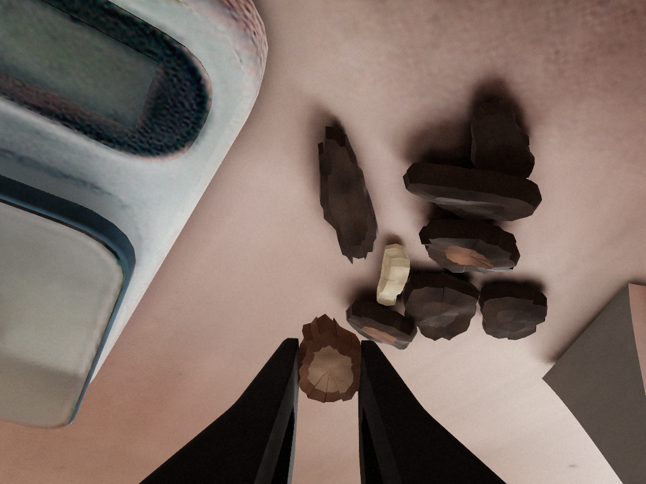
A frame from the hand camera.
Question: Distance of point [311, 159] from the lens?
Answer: 125 mm

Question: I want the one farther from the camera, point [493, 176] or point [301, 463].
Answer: point [301, 463]

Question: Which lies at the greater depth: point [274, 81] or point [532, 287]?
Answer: point [532, 287]

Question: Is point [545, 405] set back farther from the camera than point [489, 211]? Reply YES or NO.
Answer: YES

